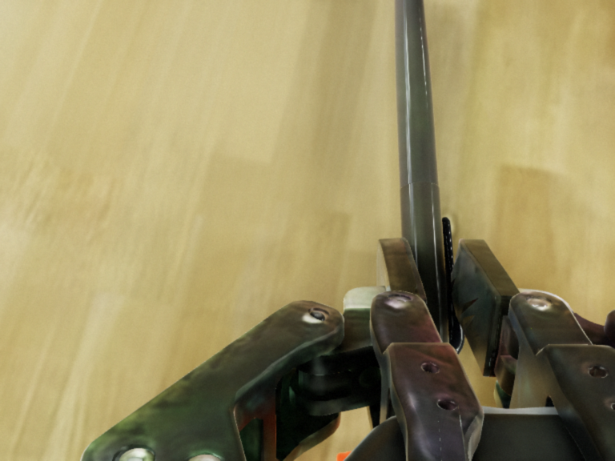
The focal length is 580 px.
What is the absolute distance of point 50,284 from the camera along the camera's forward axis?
0.184 meters

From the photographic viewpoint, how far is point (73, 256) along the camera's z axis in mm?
187

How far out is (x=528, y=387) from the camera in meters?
0.111

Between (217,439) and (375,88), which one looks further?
(375,88)

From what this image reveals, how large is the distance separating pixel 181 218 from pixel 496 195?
0.105m

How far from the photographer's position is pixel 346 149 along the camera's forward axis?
199 millimetres

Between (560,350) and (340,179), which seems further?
(340,179)

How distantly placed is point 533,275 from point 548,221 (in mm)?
20

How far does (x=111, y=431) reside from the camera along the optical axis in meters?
0.086

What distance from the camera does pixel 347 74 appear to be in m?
0.209

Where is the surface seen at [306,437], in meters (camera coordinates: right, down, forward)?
(0.000, 0.042, 0.118)

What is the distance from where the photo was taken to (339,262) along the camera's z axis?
0.186m

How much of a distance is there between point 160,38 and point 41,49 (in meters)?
0.044

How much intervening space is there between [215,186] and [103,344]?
6.2 cm

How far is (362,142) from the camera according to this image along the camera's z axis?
0.200 meters

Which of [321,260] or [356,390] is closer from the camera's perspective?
[356,390]

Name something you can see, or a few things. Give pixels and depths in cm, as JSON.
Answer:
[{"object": "black pen", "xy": [417, 82], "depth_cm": 18.6}]

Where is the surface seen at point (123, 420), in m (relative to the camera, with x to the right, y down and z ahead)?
(-0.028, 0.029, 0.088)
